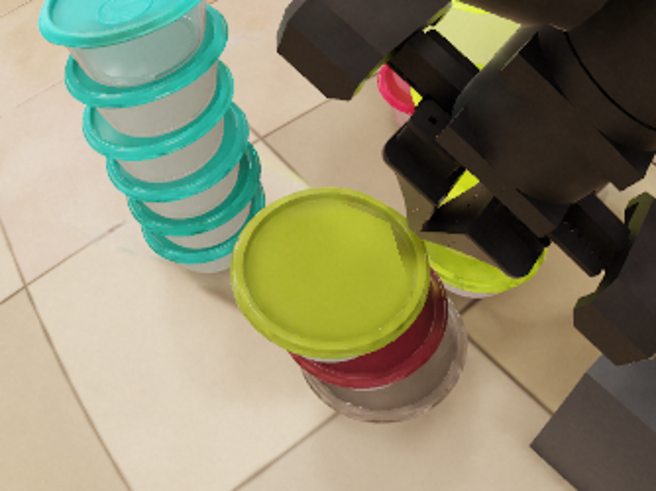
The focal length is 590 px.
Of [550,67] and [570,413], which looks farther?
[570,413]

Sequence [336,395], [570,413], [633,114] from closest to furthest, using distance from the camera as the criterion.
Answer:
1. [633,114]
2. [570,413]
3. [336,395]

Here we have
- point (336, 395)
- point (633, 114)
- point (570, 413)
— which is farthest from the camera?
point (336, 395)

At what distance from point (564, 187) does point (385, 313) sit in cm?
24.7

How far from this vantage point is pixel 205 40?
1.474 ft

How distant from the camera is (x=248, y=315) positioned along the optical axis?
40.0 cm

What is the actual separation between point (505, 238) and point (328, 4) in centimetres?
10.7

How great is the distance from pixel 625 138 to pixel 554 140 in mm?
21

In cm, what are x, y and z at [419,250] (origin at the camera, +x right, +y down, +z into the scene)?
(6.7, 0.4, 42.6)

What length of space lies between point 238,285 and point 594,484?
340mm

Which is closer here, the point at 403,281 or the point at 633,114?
the point at 633,114

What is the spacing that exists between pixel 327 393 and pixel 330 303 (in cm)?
12.7

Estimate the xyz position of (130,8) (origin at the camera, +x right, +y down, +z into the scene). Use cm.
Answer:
(-14.8, -16.7, 38.7)

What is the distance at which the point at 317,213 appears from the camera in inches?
17.79

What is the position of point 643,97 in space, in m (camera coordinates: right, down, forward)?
(0.075, -0.035, 0.123)

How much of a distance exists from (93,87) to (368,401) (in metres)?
0.34

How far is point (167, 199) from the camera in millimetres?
504

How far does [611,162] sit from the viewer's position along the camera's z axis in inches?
5.63

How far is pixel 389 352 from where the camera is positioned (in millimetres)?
453

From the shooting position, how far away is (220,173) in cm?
51.2

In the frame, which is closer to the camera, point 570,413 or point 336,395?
point 570,413

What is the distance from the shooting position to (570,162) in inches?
6.10

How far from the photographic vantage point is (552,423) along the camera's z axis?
17.32 inches
